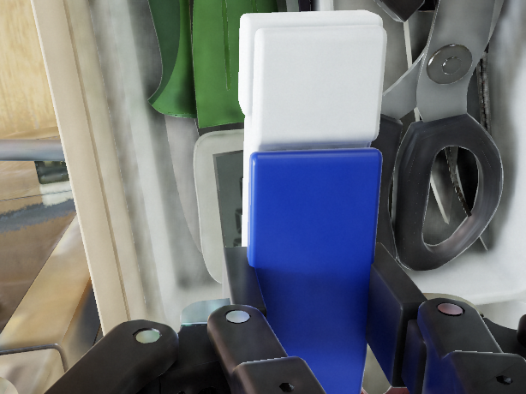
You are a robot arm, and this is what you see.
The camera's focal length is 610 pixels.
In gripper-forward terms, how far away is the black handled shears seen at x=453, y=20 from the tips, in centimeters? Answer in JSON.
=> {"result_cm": 10.9}
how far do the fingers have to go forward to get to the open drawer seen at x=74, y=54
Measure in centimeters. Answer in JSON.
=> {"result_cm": 7.6}
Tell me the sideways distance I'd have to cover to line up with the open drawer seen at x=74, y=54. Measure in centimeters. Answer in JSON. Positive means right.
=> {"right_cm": -7.0}
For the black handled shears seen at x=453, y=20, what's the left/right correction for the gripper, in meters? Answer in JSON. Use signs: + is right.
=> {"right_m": 0.083}
